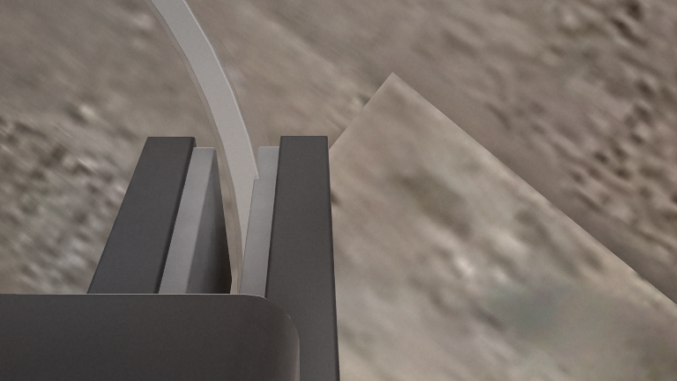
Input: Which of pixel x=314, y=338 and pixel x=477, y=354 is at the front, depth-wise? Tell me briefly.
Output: Going with pixel x=314, y=338.
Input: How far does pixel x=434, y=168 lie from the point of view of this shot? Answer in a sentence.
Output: It's about 18.7 cm away.
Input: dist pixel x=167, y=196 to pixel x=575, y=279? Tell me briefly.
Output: About 11.7 cm, straight-line.
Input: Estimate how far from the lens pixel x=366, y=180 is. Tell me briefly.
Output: Depth: 19.1 cm.
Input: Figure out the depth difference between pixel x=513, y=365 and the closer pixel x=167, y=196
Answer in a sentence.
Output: The gap is 9.2 cm.
